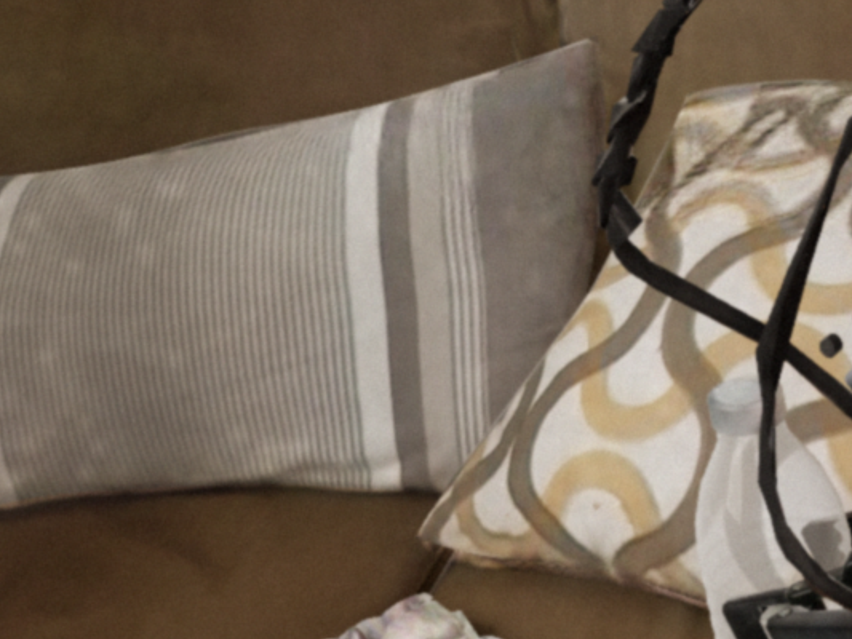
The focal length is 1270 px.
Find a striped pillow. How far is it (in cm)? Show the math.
Position in the image: (294, 238)
Endpoints: (219, 135), (294, 483)
Apparent size = sqrt((294 - 219)^2 + (483 - 135)^2) = 356 px
Real size ≈ 28.3 cm
Depth = focal length * real size / apparent size = 1270 * 28.3 / 356 = 101.0 cm
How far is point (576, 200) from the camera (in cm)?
94.7
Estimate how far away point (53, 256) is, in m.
1.02
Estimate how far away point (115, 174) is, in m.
1.04
